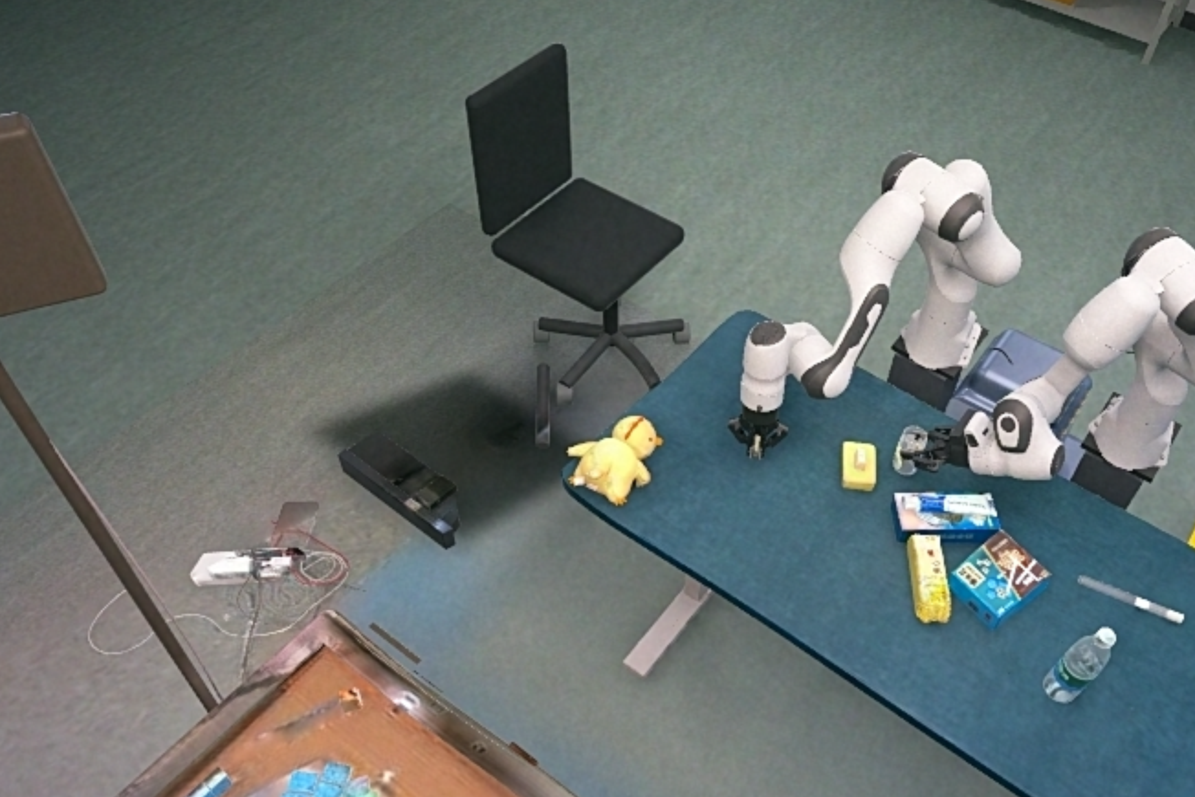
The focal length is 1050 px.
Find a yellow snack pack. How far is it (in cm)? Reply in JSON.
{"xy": [933, 585], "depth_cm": 209.5}
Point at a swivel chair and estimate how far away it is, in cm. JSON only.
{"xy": [530, 110], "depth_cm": 303.5}
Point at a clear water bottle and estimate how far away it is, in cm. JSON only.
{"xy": [1076, 673], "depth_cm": 190.4}
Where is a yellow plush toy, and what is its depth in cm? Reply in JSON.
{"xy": [631, 436], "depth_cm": 225.5}
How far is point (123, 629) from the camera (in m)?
2.79
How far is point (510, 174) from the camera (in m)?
3.10
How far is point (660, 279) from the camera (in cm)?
381.0
